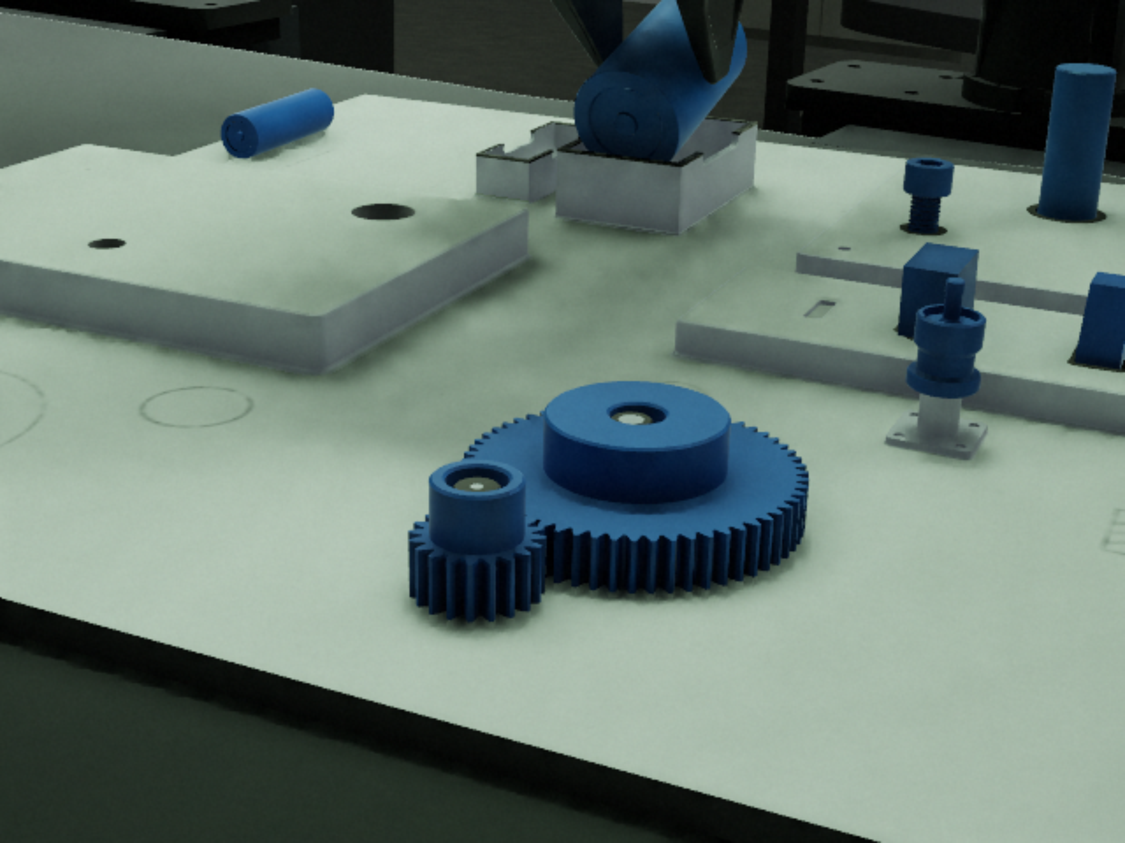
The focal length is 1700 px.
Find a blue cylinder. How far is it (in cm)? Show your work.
Location: (259, 127)
Endpoints: (270, 101), (284, 144)
Apparent size = √((284 − 270)² + (144 − 101)²) = 45 px
Physical size ≈ 1.5 cm
Distance from the camera = focal length × physical size ÷ apparent size = 1700 × 1.5 ÷ 45 = 56.7 cm
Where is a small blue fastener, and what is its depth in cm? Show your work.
Location: (921, 176)
Endpoints: (929, 158), (929, 233)
Apparent size = 233 − 158 = 75 px
Physical size ≈ 2.0 cm
Distance from the camera = focal length × physical size ÷ apparent size = 1700 × 2.0 ÷ 75 = 45.3 cm
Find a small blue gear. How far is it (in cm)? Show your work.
Location: (471, 533)
Endpoints: (477, 460), (477, 617)
Apparent size = 617 − 460 = 157 px
Physical size ≈ 2.6 cm
Distance from the camera = focal length × physical size ÷ apparent size = 1700 × 2.6 ÷ 157 = 28.2 cm
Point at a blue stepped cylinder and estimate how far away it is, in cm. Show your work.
Location: (948, 359)
Endpoints: (941, 398), (952, 277)
Apparent size = √((952 − 941)² + (398 − 277)²) = 121 px
Physical size ≈ 2.4 cm
Distance from the camera = focal length × physical size ÷ apparent size = 1700 × 2.4 ÷ 121 = 33.7 cm
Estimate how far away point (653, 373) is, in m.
0.380
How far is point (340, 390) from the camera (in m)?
0.366
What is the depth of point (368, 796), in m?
0.239
